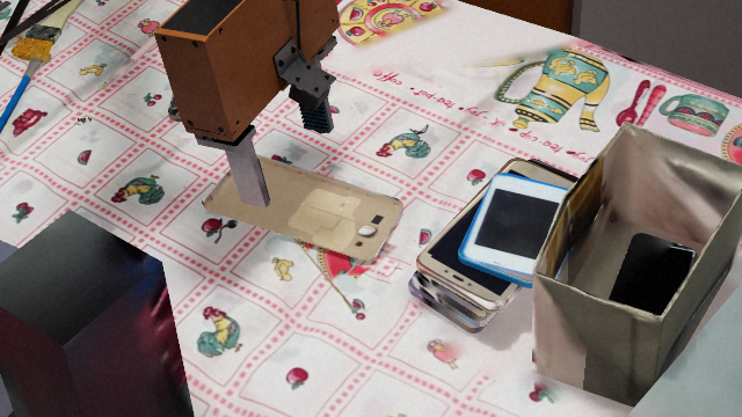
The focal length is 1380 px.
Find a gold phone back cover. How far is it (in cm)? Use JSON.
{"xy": [310, 200], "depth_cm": 114.7}
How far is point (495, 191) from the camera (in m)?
1.074
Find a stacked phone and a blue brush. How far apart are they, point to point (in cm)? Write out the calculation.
Stacked phone: at (439, 299), depth ≈ 104.2 cm
Blue brush: at (26, 79), depth ≈ 127.3 cm
Offset across the image ≈ 41.4 cm
Depth offset = 127.3 - 104.2 = 23.1 cm
Straight-line distance = √(offset across the image² + depth offset²) = √(41.4² + 23.1²) = 47.4 cm
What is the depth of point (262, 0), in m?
0.986
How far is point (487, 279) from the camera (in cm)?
101.8
